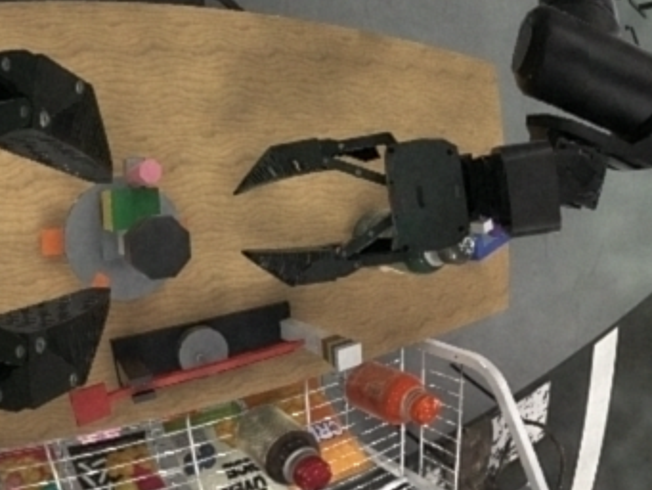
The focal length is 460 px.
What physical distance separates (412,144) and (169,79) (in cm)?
22.0

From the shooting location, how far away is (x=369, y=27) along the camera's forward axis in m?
1.69

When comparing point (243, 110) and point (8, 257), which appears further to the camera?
point (243, 110)

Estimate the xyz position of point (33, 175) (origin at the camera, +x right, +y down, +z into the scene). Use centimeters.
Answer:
(-23.2, -5.6, 31.4)

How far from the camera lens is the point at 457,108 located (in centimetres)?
59.7

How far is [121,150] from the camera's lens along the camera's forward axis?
0.35m

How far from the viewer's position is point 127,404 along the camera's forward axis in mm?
368

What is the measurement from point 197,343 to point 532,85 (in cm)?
34.3

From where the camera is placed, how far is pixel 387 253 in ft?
1.13

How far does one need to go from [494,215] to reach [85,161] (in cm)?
23.9

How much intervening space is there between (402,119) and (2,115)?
48.9cm

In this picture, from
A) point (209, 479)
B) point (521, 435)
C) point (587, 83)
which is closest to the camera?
point (587, 83)

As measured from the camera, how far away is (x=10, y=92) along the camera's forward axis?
101 millimetres

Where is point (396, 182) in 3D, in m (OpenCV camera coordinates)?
(0.049, -0.043, 0.318)

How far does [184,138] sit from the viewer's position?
1.270ft

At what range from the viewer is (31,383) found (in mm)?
111

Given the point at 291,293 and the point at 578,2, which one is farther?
the point at 291,293
